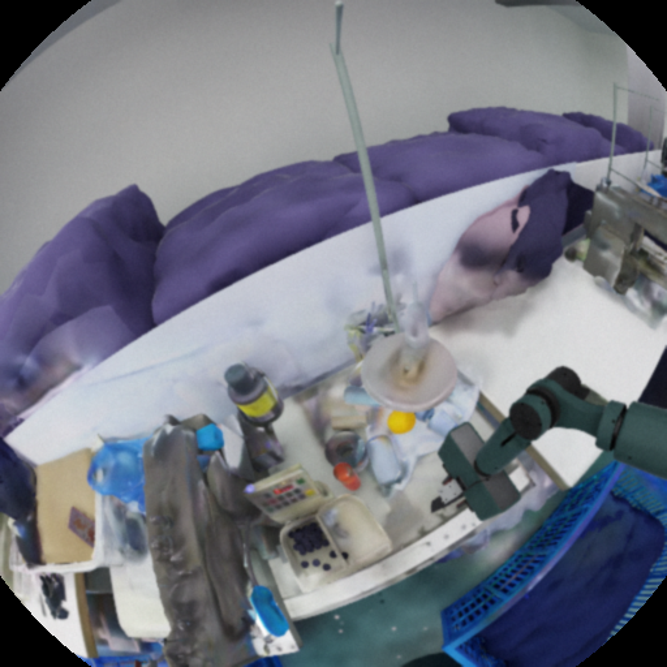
| the beige tray at (354, 532) depth (from camera) | 421 mm |
| depth reading for pixel (529, 278) | 656 mm |
| camera-to-pale blue cylinder at (387, 459) distance | 529 mm |
| camera-to-pixel (278, 452) distance | 514 mm |
| true distance the pale blue cylinder at (387, 459) to the beige tray at (354, 532) | 164 mm |
| the beige control panel at (308, 494) or pixel (325, 431) farther away | pixel (325, 431) |
| excess range of pixel (332, 399) relative to pixel (229, 378) | 265 mm |
